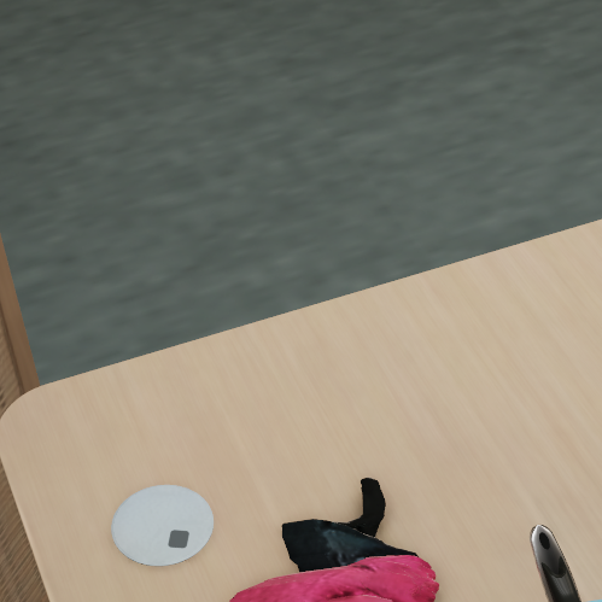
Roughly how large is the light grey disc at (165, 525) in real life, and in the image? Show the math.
Physical size ≈ 7.8 cm
Edge pixels: (111, 525), (213, 525)
Size in the image = 213 - 111 = 102 px
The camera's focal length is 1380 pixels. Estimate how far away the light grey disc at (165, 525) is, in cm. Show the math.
Distance = focal length × physical size / size in the image = 1380 × 7.8 / 102 = 105.5 cm
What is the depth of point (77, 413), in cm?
113.2
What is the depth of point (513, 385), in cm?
113.7
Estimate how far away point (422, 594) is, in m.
0.98
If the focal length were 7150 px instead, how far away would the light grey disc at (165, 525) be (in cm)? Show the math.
Distance = focal length × physical size / size in the image = 7150 × 7.8 / 102 = 546.8 cm
